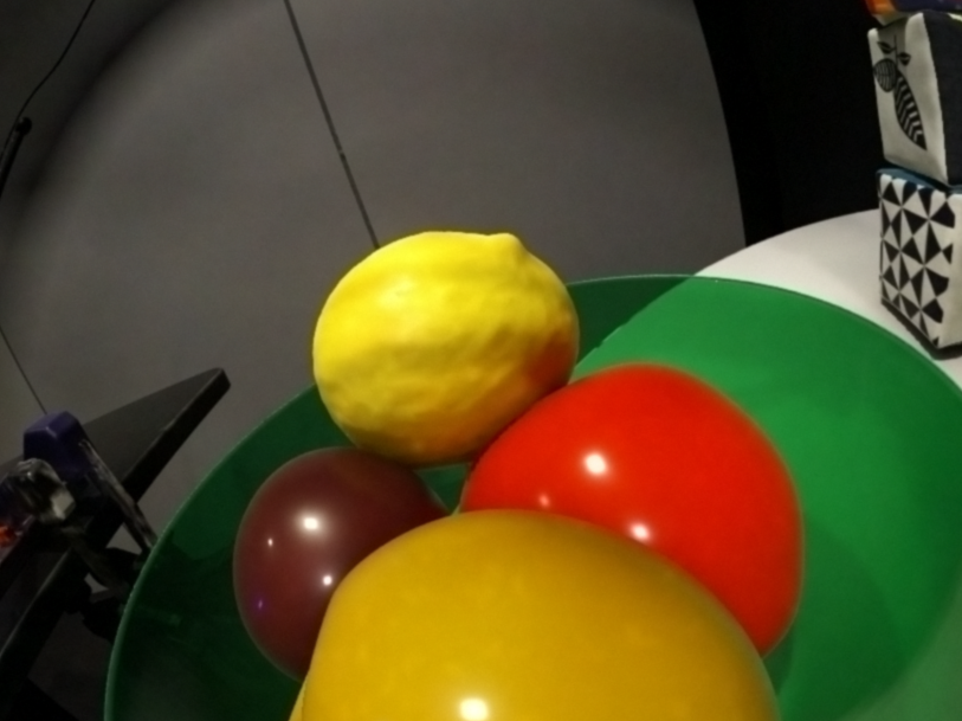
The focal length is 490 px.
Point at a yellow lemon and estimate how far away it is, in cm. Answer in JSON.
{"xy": [410, 372], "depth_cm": 8.6}
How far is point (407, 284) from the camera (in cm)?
8.6
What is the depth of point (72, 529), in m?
0.159
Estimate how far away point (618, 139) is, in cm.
105.5
